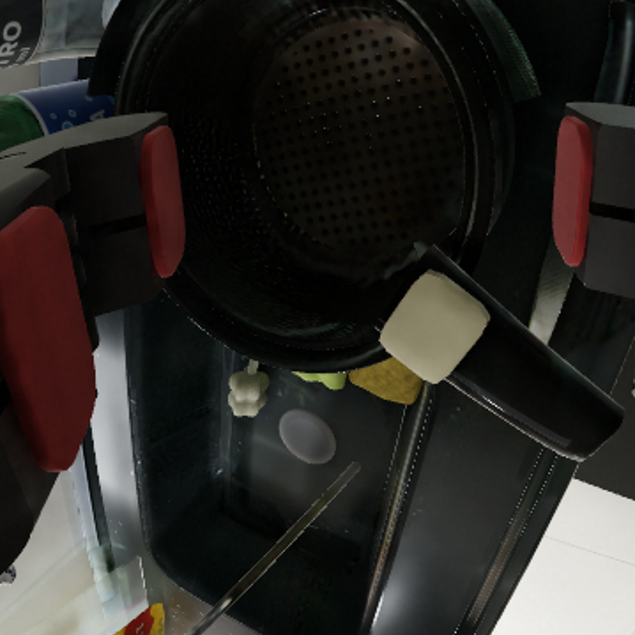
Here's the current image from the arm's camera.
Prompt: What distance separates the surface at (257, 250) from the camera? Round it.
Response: about 16 in

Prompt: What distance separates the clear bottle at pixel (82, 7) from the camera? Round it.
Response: about 14 in

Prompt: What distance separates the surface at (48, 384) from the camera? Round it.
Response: about 3 in

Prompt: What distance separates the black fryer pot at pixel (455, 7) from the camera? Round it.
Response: about 9 in

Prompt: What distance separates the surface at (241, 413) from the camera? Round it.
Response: about 26 in

